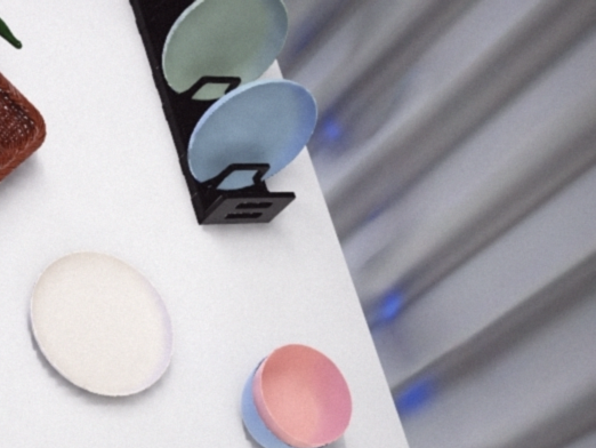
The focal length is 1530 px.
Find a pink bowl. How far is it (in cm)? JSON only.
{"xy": [319, 413], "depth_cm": 205.1}
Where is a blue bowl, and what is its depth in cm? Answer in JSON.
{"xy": [272, 440], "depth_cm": 197.2}
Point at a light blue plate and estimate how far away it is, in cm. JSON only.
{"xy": [255, 127], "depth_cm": 215.1}
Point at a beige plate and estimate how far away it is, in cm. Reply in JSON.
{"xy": [77, 293], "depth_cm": 199.3}
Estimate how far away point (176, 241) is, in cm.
211.6
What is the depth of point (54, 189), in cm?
205.8
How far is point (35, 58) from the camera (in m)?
2.15
